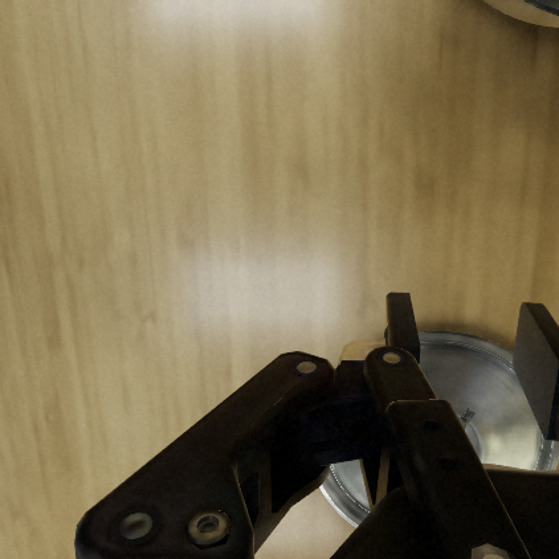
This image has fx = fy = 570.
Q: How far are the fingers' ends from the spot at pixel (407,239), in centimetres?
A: 8.3
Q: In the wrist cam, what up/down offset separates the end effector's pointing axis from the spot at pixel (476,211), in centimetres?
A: 1.3 up
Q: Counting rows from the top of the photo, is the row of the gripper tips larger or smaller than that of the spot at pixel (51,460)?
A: smaller
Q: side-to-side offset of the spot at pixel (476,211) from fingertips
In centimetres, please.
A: 1.8 to the right
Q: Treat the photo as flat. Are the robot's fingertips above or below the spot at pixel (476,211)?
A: below
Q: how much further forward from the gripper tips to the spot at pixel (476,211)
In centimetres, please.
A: 8.2
